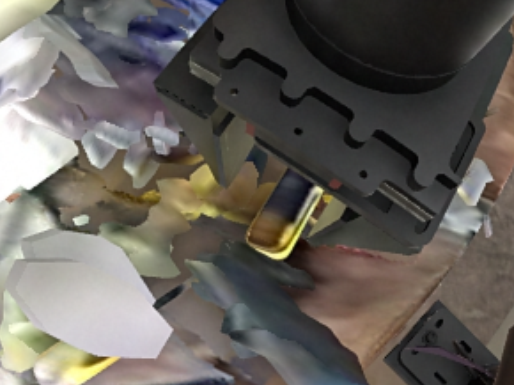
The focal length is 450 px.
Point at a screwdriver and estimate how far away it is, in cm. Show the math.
Pixel: (302, 194)
Endpoints: (264, 203), (303, 227)
Apparent size = √((303 − 264)² + (227 − 203)²) = 46 px
Physical size ≈ 2.2 cm
Distance = focal length × physical size ÷ apparent size = 450 × 2.2 ÷ 46 = 21.5 cm
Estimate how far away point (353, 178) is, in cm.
11.2
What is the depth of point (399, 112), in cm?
10.9
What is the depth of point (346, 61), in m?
0.10
